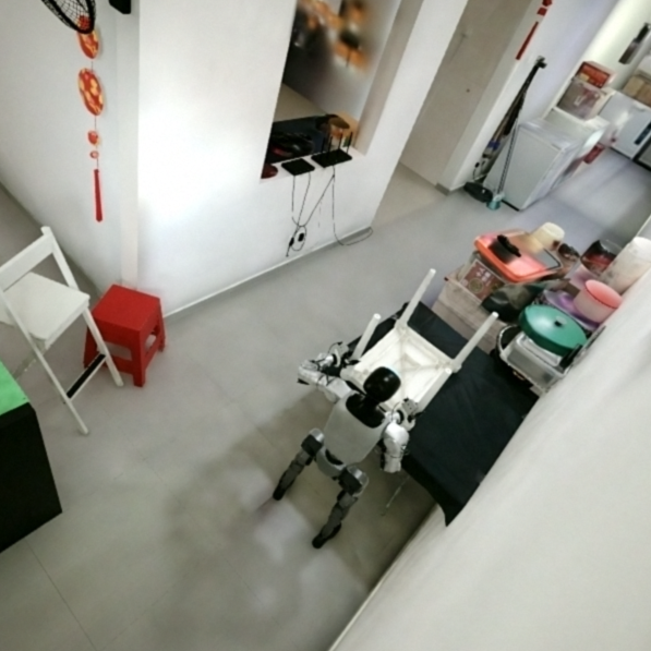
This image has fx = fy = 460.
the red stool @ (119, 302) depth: 8.2 ft
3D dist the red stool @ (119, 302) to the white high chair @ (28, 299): 1.6 ft
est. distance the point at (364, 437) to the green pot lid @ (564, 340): 4.4 ft
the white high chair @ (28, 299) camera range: 6.9 ft
